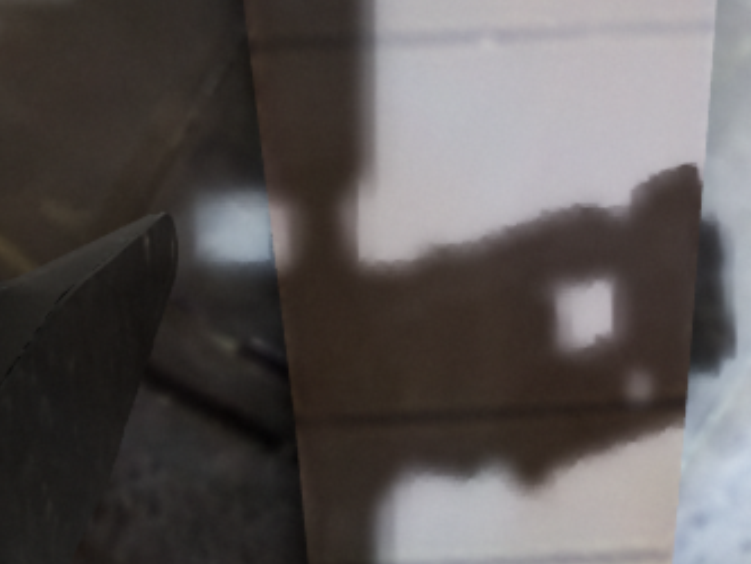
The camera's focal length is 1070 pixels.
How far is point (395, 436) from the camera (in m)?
0.185
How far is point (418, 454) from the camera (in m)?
0.186
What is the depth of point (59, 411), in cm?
9.1
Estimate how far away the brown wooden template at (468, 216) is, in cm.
18.1
